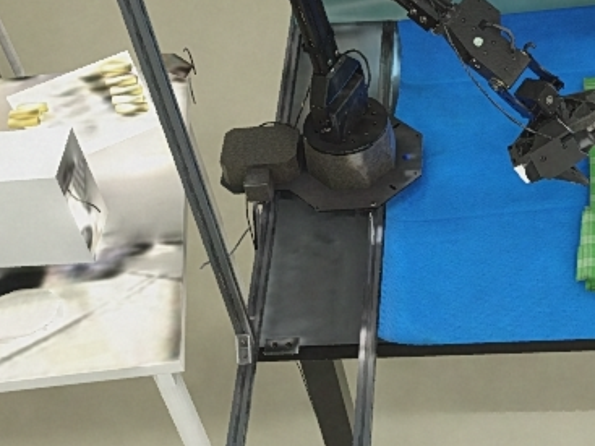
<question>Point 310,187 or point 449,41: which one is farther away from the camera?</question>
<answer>Point 310,187</answer>
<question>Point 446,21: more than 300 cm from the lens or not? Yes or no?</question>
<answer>No</answer>
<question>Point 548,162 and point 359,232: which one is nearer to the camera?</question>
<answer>Point 548,162</answer>
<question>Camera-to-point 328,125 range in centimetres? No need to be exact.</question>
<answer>167 cm</answer>
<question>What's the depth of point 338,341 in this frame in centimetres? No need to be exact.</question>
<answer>160 cm</answer>
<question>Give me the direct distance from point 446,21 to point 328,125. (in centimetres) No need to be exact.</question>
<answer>27 cm</answer>
